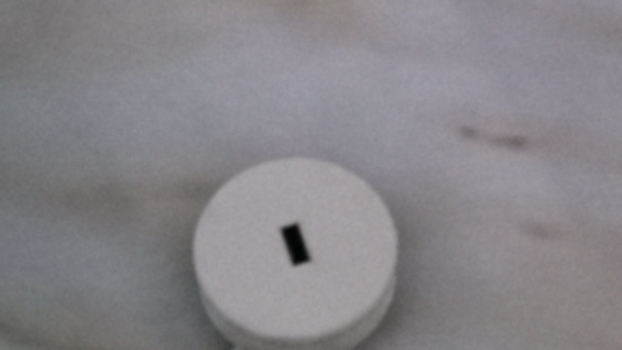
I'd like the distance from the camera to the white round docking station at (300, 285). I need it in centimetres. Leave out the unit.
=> 33.9
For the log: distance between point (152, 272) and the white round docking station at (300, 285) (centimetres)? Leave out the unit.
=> 5.3
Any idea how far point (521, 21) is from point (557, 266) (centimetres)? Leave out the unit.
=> 9.6
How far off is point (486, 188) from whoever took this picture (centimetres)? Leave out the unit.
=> 38.3
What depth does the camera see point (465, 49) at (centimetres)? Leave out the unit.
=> 41.1
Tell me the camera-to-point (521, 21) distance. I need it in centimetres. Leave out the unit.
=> 41.7
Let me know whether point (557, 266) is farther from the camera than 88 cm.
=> No
